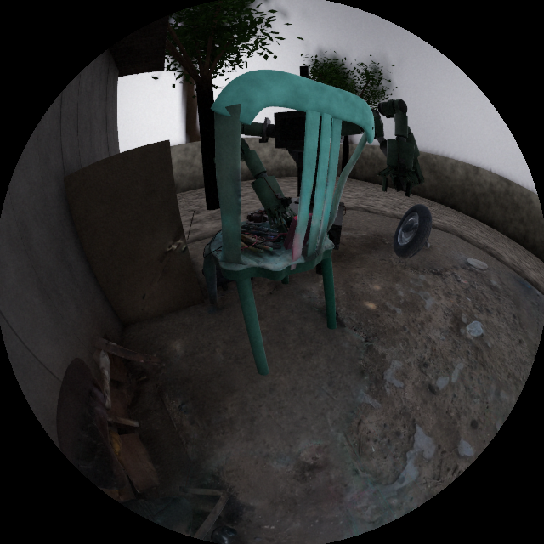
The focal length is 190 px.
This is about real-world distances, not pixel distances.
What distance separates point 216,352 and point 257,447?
425mm

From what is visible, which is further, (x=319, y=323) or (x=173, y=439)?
(x=319, y=323)

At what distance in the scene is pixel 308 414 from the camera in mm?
507

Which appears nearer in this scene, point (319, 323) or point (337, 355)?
point (337, 355)

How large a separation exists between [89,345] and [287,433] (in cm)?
76.7

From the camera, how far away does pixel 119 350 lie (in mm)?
436

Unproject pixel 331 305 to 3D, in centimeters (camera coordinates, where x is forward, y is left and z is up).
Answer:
(77.0, -25.3, -14.2)

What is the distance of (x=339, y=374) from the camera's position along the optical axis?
24.68 inches

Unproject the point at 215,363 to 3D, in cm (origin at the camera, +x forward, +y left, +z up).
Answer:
(68.8, 22.8, -36.9)

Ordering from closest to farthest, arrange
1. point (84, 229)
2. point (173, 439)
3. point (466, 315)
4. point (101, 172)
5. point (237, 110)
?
point (237, 110), point (173, 439), point (101, 172), point (84, 229), point (466, 315)

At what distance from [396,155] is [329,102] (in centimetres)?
33.6

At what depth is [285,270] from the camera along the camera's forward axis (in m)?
0.500

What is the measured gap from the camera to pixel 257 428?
472mm

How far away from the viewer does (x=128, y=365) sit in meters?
0.597

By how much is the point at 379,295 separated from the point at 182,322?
109.6 centimetres

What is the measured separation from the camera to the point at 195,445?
1.291 feet

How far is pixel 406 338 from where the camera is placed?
711 mm

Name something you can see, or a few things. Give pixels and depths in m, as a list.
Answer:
- wheel (409,225): 1.128 m
